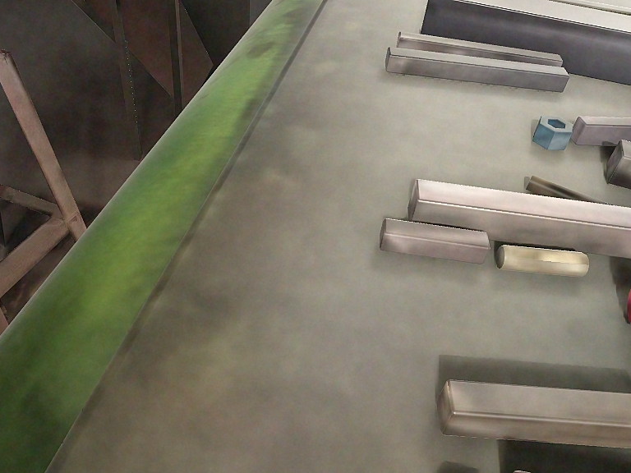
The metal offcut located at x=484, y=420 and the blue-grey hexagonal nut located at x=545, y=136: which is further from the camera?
the blue-grey hexagonal nut
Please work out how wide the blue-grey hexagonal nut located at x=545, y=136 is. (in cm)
about 1.1cm
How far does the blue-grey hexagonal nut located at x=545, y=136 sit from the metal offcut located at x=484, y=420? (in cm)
about 11.0cm
